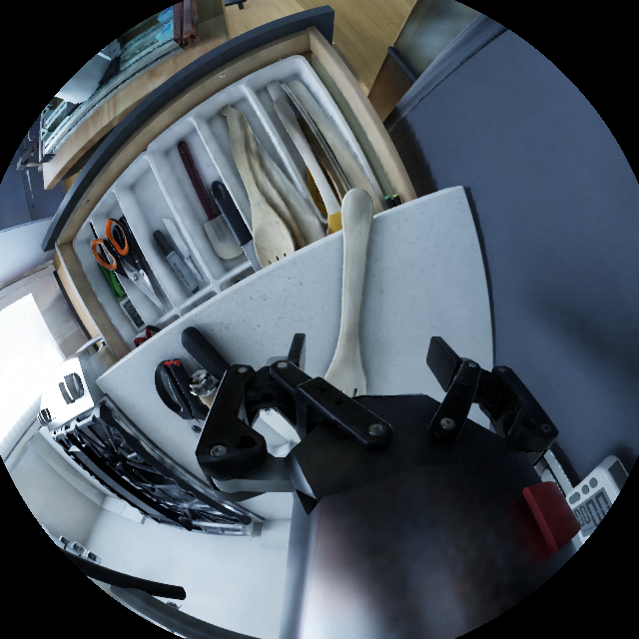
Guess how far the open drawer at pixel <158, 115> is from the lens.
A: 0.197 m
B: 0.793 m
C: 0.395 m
A
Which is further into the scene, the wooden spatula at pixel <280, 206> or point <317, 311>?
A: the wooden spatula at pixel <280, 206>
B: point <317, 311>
A
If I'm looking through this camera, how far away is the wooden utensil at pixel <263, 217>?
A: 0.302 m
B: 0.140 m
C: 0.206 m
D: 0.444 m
A
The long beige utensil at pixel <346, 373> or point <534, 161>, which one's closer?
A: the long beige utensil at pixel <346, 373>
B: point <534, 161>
B
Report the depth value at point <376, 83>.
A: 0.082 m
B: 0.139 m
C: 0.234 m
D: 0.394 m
C
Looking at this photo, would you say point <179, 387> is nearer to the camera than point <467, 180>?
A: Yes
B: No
B
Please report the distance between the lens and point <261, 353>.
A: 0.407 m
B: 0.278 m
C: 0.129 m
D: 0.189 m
B
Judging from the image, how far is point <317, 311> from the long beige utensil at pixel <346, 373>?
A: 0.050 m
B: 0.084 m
B
